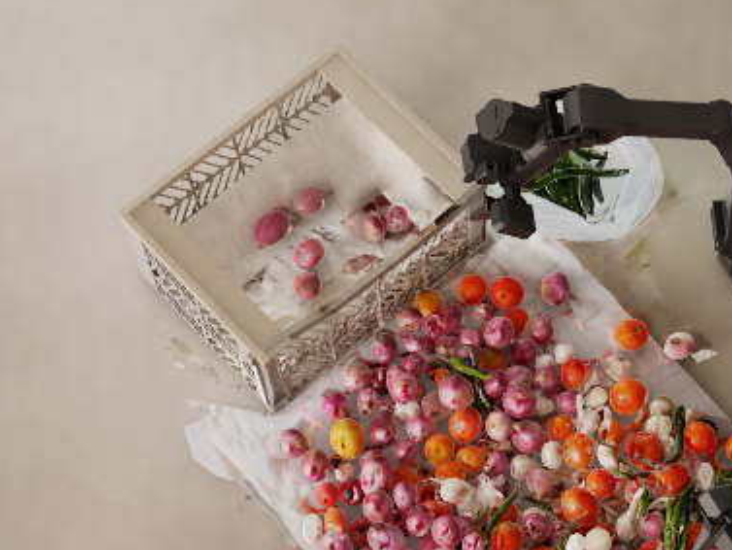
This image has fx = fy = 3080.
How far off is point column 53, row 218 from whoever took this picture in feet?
About 15.0 feet

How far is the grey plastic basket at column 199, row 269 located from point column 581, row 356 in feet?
About 1.9 feet

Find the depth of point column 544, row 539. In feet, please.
About 14.0 feet

